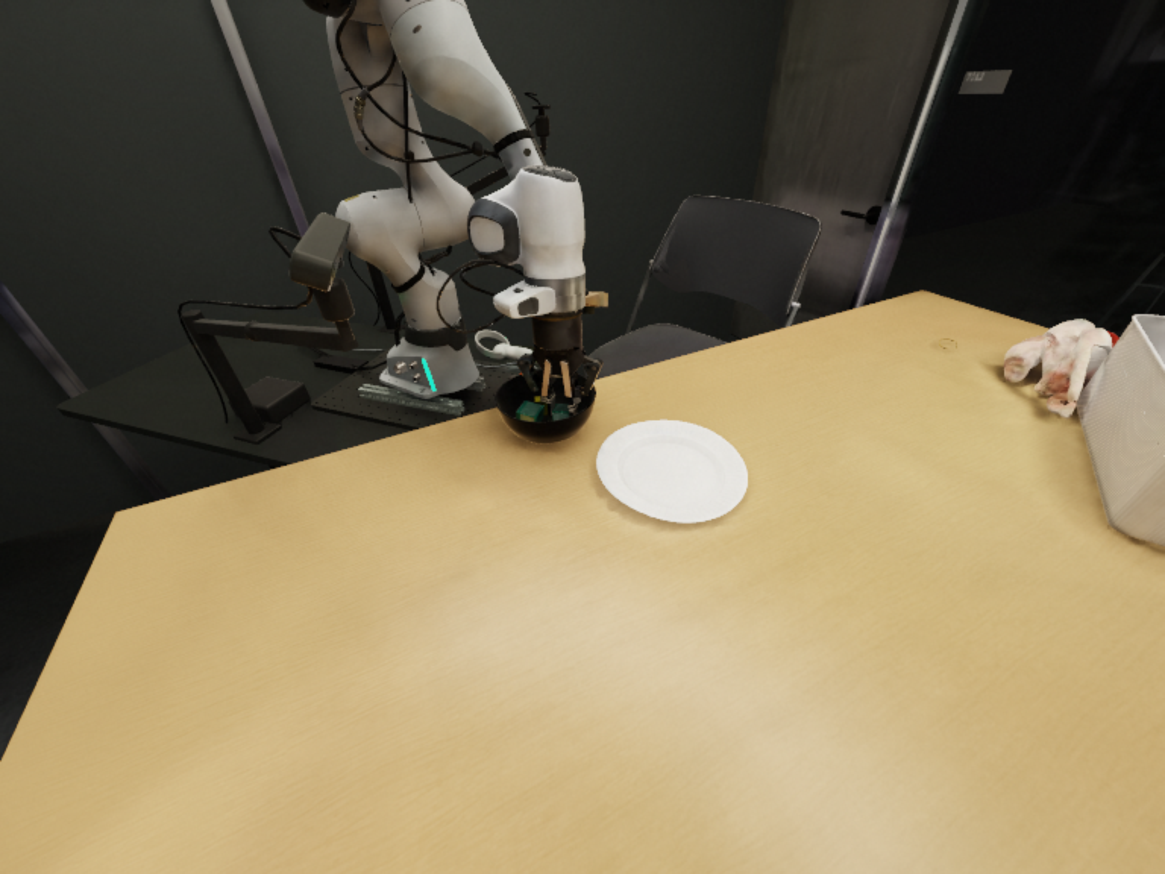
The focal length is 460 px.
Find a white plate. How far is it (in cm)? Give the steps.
Position in the image: (643, 469)
Edge pixels: (598, 452), (746, 489)
Apparent size = sqrt((746 - 598)^2 + (489 - 452)^2) = 153 px
Physical size ≈ 22.3 cm
Distance from the camera = focal length * physical size / apparent size = 460 * 22.3 / 153 = 67.0 cm
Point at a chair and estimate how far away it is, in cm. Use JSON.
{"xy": [703, 245], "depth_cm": 148.5}
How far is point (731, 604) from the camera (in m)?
0.525
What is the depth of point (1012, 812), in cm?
36.9
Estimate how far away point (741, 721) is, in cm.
42.8
